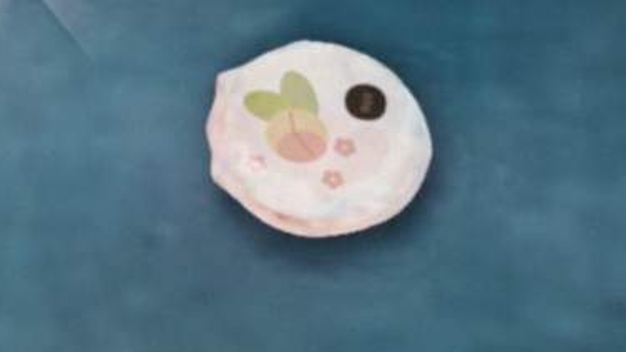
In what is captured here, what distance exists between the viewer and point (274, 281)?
0.379m

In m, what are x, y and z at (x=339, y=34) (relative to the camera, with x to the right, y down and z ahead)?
(0.010, -0.055, 0.411)

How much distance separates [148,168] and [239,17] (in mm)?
72

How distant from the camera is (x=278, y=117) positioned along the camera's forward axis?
0.374 m

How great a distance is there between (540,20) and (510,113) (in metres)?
0.042

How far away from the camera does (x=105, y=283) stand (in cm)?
37.7

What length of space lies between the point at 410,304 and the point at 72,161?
5.34 inches

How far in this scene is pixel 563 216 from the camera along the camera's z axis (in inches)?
15.33

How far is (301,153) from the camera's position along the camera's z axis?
0.370m

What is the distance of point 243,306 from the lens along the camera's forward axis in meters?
0.375

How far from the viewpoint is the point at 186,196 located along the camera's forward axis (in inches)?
15.28

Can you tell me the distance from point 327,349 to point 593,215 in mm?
108

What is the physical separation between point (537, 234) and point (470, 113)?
0.051m

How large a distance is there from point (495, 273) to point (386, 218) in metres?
0.045

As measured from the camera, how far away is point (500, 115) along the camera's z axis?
1.318ft

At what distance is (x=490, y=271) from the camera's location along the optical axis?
38.2 cm

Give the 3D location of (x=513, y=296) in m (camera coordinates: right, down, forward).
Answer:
(0.070, 0.042, 0.379)

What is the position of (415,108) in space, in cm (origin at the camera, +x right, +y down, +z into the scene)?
(3.7, -2.4, 37.9)
